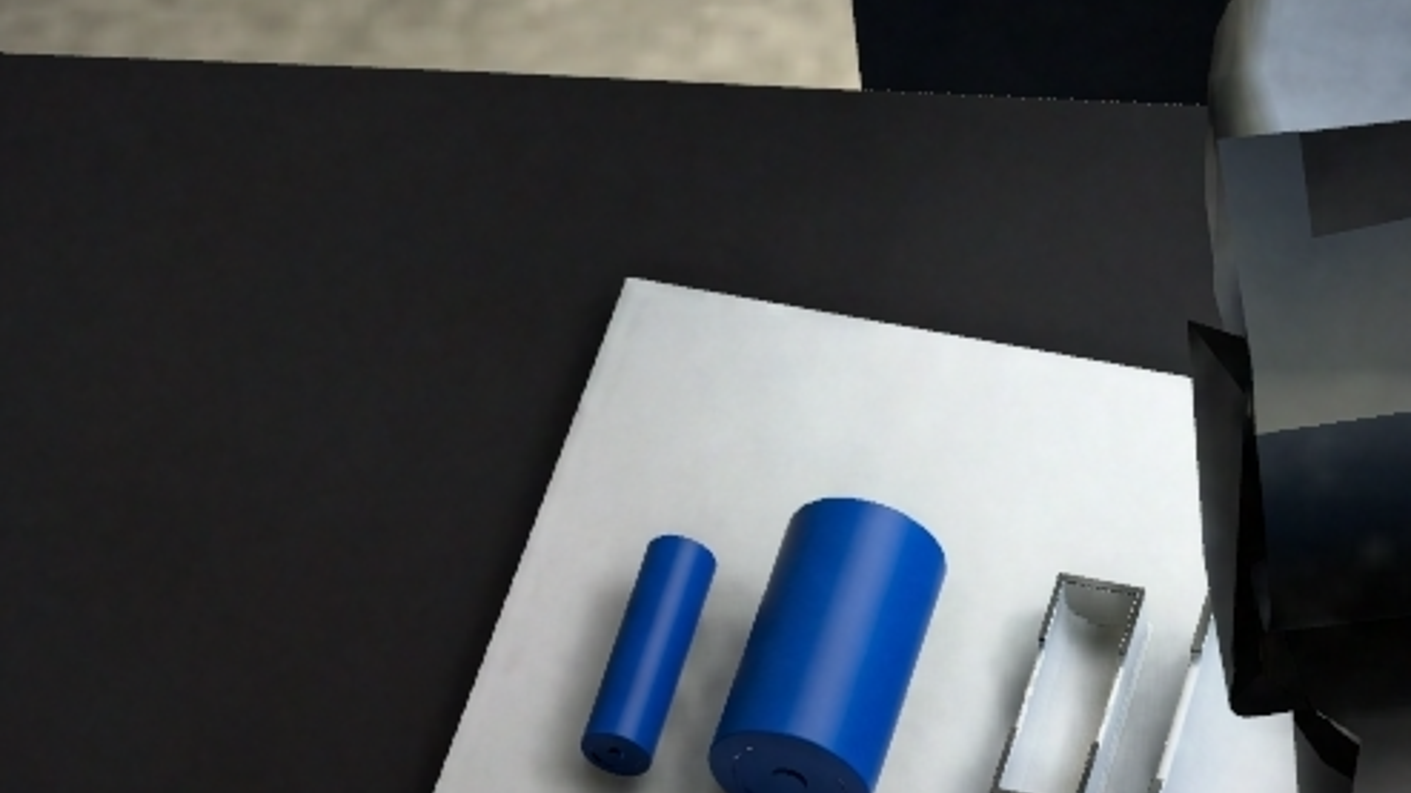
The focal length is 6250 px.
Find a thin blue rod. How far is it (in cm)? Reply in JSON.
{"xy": [653, 648], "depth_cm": 123.9}
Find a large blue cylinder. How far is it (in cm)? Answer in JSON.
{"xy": [865, 619], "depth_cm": 122.0}
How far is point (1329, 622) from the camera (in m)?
0.908
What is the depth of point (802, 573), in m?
1.226
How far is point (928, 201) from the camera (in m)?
1.330
